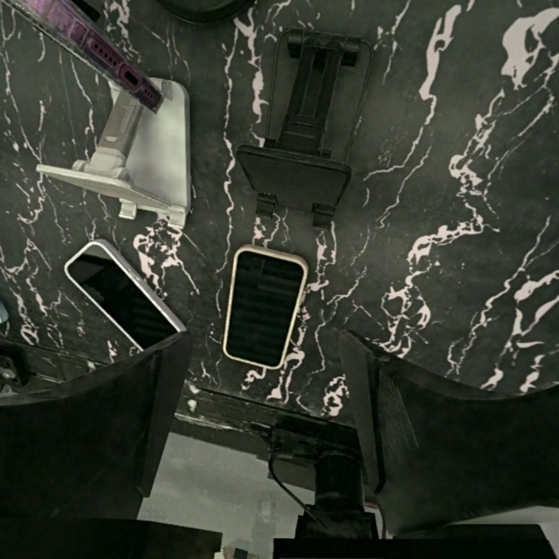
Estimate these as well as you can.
Input: Check whether the white phone stand at column 136, row 141 sits less than 6.2 in away from the jaw tips. (Y/N)
Output: N
Input: Does the phone at column 283, row 274 lie left or right of the jaws?
Output: From what I can see, right.
Input: Gripper fingertips — closer to the black phone stand at column 325, row 106 or point column 124, row 224?
Output: It's the black phone stand at column 325, row 106 that's closer.
Input: In order to align with point column 25, row 257, should the arm translate left or right?
Output: Pretty sure it's left.
Input: In this image, how far are the gripper's fingertips from point column 270, row 21? Answer in inches.
Output: 8.7 in, roughly.
